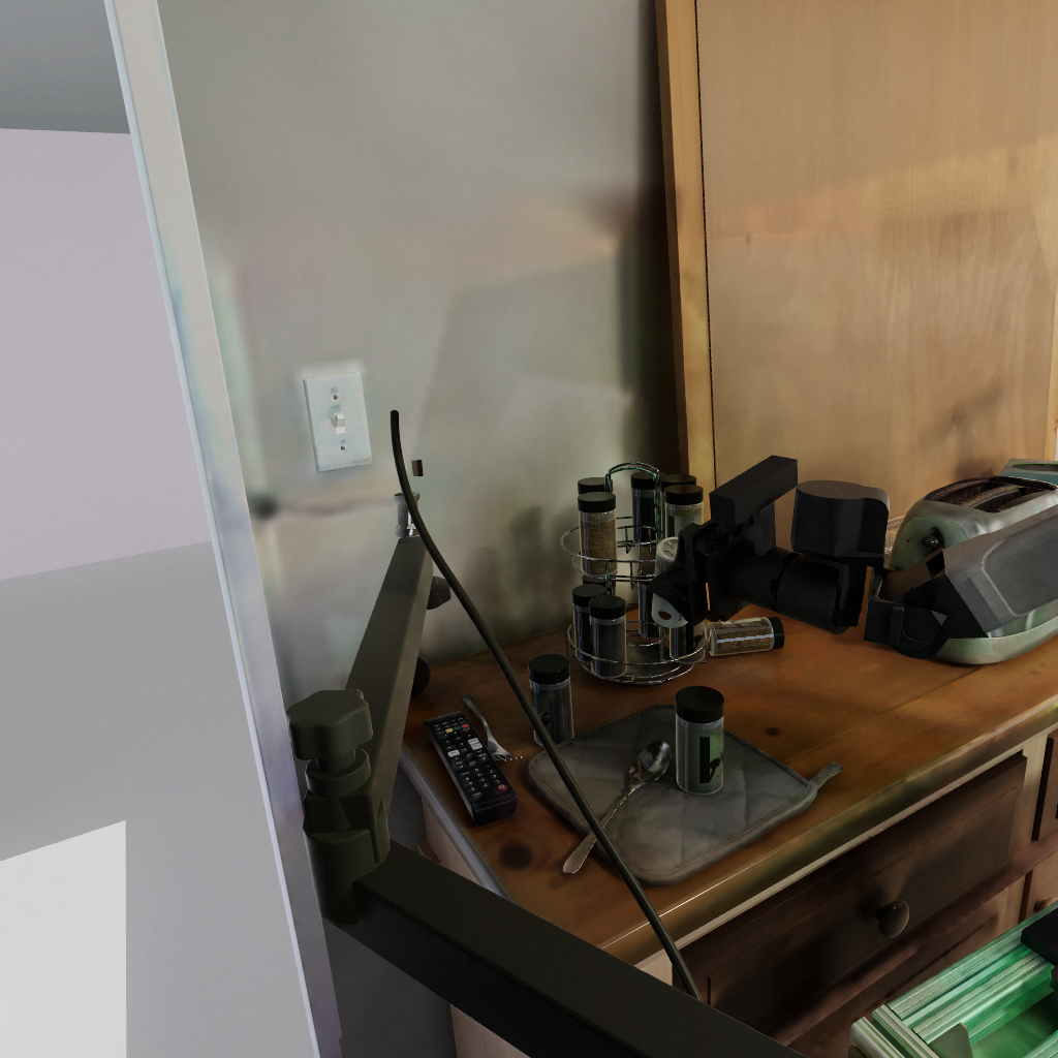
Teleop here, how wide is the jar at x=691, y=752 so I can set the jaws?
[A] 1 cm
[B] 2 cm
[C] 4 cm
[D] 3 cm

C

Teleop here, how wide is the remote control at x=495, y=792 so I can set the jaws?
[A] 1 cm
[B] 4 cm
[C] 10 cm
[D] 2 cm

B

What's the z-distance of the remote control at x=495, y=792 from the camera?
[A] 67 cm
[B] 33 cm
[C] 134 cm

A

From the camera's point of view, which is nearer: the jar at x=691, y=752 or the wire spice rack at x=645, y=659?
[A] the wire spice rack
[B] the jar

B

